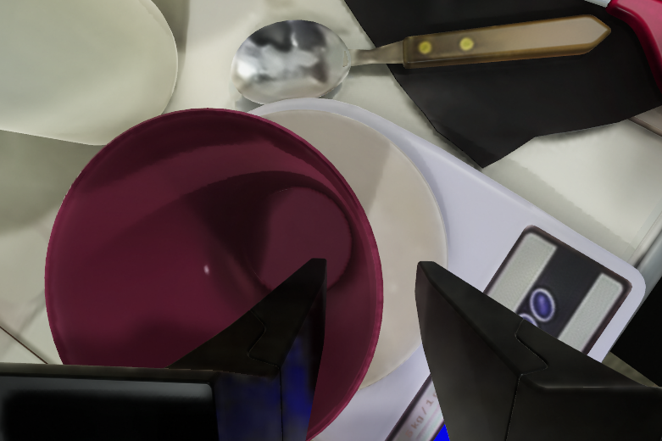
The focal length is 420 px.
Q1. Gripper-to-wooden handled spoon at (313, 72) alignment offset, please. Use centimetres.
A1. Left: 2.5 cm, up: 4.4 cm

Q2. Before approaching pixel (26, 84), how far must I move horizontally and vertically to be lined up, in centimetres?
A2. Left: 12.9 cm, up: 4.4 cm

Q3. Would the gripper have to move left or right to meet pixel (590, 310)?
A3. Right

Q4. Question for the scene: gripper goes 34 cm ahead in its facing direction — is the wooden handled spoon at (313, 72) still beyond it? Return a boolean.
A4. False

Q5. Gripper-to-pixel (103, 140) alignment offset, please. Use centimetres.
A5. Left: 14.2 cm, up: 0.8 cm

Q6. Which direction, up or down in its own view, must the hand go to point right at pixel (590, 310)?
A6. Down

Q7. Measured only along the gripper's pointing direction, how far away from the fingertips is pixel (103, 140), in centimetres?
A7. 12.8 cm

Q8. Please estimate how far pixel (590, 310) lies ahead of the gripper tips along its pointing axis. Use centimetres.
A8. 7.4 cm

